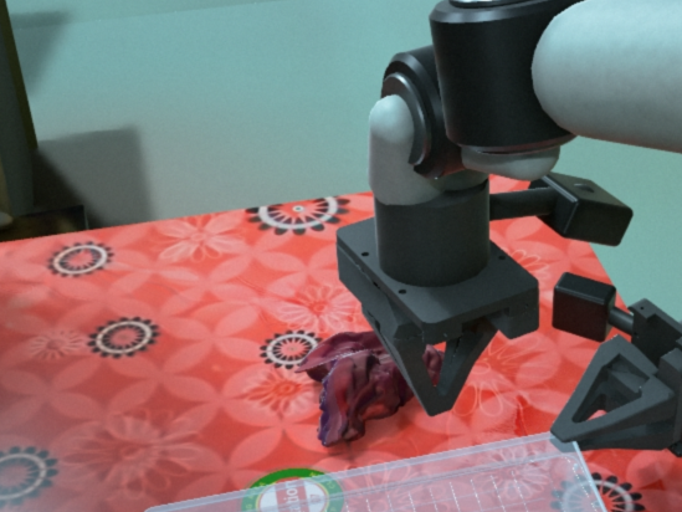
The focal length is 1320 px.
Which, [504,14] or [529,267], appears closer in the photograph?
[504,14]

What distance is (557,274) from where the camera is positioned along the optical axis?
1.197 meters

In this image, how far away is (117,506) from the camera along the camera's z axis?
3.213 ft

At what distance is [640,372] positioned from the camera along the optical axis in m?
0.883

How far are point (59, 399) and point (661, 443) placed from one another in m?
0.495

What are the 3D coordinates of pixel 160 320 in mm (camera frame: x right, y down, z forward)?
(-162, 58, 1183)

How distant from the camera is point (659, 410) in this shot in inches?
34.14

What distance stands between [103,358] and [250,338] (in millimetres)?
128

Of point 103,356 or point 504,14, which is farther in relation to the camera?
point 103,356

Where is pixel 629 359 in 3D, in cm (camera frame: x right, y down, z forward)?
(19.4, 7.0, 89.0)

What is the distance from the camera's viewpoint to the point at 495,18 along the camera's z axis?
50.2 cm

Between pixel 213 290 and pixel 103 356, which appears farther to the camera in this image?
pixel 213 290

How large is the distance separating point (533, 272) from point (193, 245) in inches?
13.07

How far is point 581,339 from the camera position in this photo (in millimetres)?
1110

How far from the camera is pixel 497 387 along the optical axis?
3.494 feet

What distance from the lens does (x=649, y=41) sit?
1.493 ft

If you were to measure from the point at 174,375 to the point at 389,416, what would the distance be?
0.632ft
